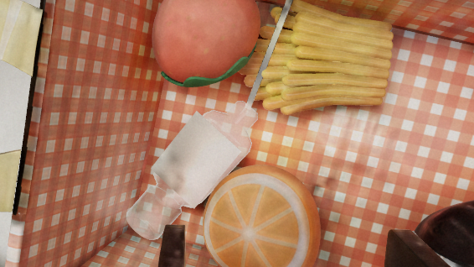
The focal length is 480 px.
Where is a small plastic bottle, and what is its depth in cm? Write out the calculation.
Location: (221, 143)
Edge pixels: (209, 111), (251, 145)
Size in pixels = √((251 − 209)² + (145 − 111)²) = 54 px
Actual size ≈ 2.6 cm
Distance = focal length × actual size ÷ size in pixels = 480 × 2.6 ÷ 54 = 23.1 cm
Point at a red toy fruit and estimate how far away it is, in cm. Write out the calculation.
Location: (201, 20)
Edge pixels: (153, 48), (259, 13)
Size in pixels = √((259 − 153)² + (48 − 13)²) = 112 px
Actual size ≈ 4.9 cm
Distance = focal length × actual size ÷ size in pixels = 480 × 4.9 ÷ 112 = 21.0 cm
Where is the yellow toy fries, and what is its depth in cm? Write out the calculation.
Location: (297, 70)
Edge pixels: (273, 52), (387, 81)
Size in pixels = √((387 − 273)² + (81 − 52)²) = 118 px
Actual size ≈ 5.3 cm
Distance = focal length × actual size ÷ size in pixels = 480 × 5.3 ÷ 118 = 21.6 cm
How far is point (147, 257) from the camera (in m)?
0.242
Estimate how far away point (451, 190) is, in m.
0.232
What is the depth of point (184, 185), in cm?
23.8
